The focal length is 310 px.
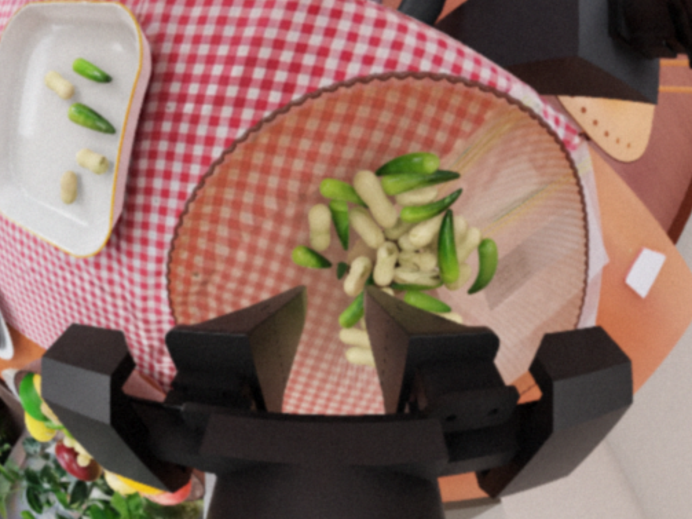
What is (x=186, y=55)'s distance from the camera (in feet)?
0.543

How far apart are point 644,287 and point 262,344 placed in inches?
18.62

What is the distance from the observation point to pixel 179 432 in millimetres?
72

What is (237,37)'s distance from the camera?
163 millimetres

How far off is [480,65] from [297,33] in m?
0.131

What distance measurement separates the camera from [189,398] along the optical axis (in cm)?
7.9

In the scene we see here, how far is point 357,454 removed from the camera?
0.162 ft

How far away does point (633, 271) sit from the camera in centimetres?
26.5

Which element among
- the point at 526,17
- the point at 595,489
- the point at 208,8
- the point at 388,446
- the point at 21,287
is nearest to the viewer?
the point at 388,446

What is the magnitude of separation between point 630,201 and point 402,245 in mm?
273

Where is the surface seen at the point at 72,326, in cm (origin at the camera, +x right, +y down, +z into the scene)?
(-9.1, 2.2, 7.2)

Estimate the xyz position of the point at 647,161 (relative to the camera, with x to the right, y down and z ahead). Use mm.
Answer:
(1436, -463, 911)

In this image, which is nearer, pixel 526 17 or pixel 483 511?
pixel 526 17

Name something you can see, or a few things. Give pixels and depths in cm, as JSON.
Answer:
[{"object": "peanut", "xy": [317, 240], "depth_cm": 21.0}, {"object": "pepper", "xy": [450, 270], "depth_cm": 21.1}]

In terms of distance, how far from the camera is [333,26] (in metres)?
0.166

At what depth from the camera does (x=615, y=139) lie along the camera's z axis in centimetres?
47.1

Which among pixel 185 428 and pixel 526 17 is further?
pixel 526 17

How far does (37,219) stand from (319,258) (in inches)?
10.84
